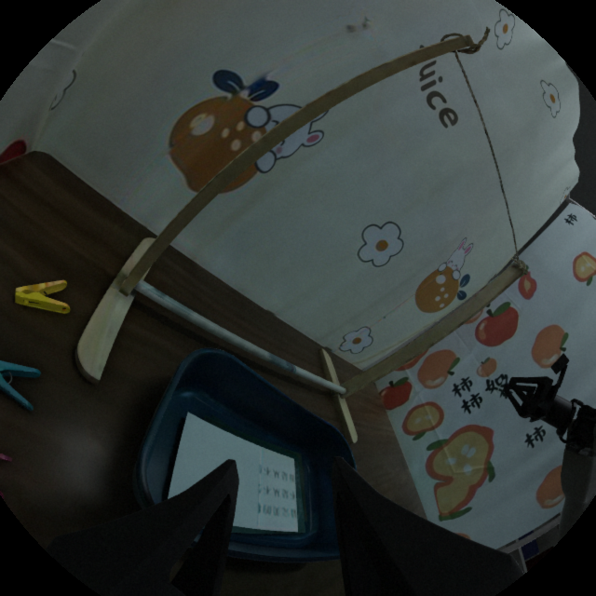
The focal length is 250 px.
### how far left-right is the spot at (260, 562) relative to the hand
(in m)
Roughly 0.030m to the left.

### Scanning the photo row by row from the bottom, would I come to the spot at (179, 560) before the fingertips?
Yes.

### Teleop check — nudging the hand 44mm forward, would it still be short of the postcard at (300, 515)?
Yes

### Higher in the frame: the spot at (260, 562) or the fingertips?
The fingertips are higher in the frame.

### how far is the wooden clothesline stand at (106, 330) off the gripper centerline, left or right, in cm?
For the wooden clothesline stand at (106, 330): 16.4cm to the left.

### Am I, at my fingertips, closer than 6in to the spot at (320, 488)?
No

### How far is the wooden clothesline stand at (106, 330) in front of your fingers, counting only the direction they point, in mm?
93mm from the fingertips.

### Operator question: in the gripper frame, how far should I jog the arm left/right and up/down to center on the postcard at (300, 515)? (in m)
To line the gripper up with the postcard at (300, 515) in its own frame, it should move 0.008m to the right and 0.182m down.

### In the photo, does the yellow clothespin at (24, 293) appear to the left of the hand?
Yes

